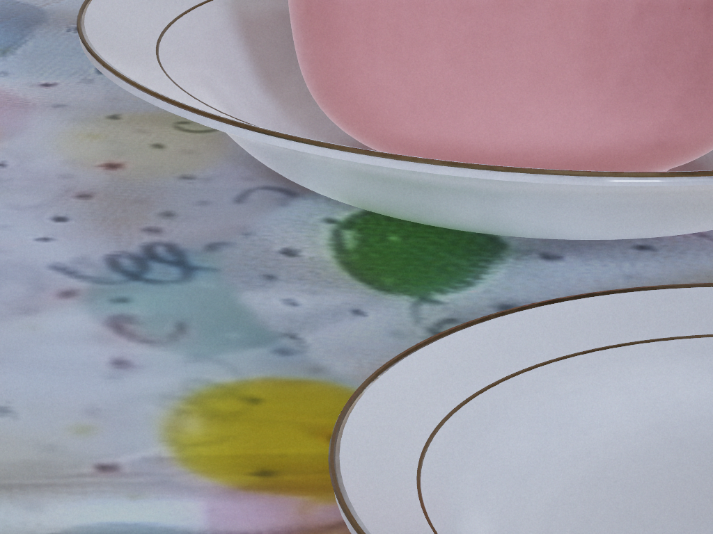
How far away from the viewer does the surface at x=136, y=46 sit? [mm] -> 554
Which has more distance from the camera: the surface at x=684, y=388 or the surface at x=315, y=103? -> surface at x=315, y=103
From this vantage point, how far off is the surface at x=519, y=160? [mm] -> 522
distance from camera to the surface at x=523, y=122? [mm] -> 515
The surface at x=416, y=352 nearer to the lens than the surface at x=592, y=167? -> Yes.
